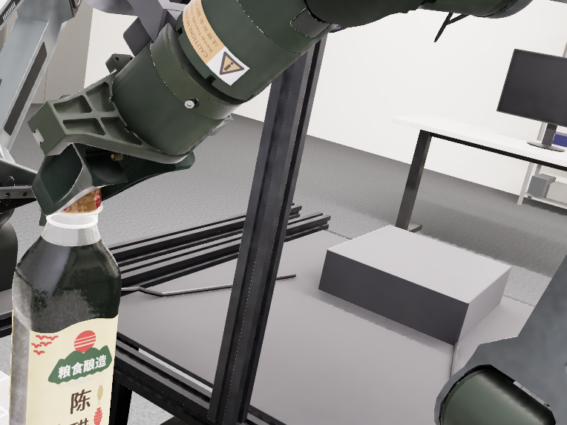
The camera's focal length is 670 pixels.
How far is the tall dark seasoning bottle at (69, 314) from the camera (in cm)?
42.8
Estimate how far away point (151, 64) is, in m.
0.338
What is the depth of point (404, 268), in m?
1.028
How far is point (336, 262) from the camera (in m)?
1.043
